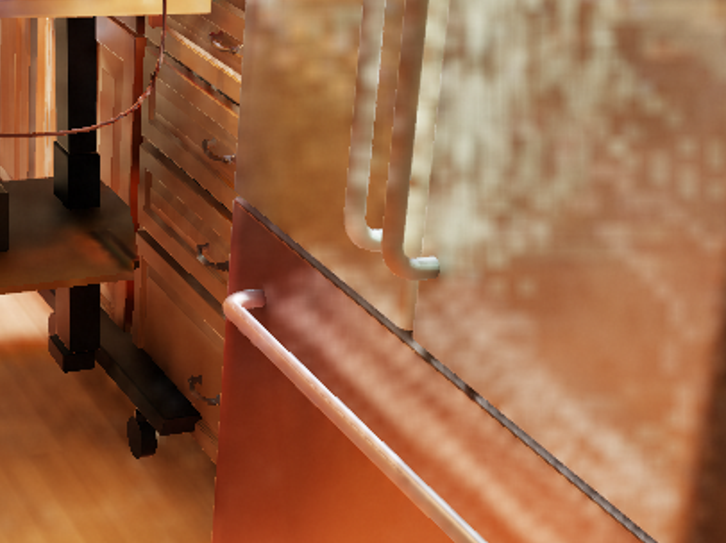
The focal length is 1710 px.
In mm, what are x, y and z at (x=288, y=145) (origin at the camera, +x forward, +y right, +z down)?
(1950, -85, -144)

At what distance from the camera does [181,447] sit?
3.002 m

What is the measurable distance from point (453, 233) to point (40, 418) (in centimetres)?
158.9

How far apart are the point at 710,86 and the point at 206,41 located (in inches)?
54.81

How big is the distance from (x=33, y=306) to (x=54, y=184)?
0.695 metres

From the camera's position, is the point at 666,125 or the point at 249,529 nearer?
the point at 666,125

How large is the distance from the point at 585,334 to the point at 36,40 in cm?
214.3

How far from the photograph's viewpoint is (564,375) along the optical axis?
59.00 inches

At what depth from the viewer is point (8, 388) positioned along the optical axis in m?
3.153

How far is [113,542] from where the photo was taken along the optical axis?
269.2 centimetres

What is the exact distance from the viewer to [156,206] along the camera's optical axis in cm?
282.8

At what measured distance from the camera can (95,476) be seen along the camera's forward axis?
9.452 feet

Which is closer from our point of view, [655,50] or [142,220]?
[655,50]

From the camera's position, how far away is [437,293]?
1682mm

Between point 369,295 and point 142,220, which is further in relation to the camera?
point 142,220

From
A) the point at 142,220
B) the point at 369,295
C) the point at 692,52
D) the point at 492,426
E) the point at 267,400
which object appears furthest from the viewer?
the point at 142,220

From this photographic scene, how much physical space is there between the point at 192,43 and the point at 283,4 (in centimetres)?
73.0

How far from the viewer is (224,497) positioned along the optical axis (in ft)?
7.324

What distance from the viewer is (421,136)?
1.682 meters

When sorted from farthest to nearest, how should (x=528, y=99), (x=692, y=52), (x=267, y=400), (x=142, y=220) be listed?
(x=142, y=220) > (x=267, y=400) > (x=528, y=99) > (x=692, y=52)

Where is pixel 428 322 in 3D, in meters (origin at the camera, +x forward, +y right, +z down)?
(1.704, 0.065, 0.051)

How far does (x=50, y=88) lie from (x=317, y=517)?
156.5 centimetres

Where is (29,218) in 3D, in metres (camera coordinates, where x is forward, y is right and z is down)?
(2.765, -0.542, -0.086)
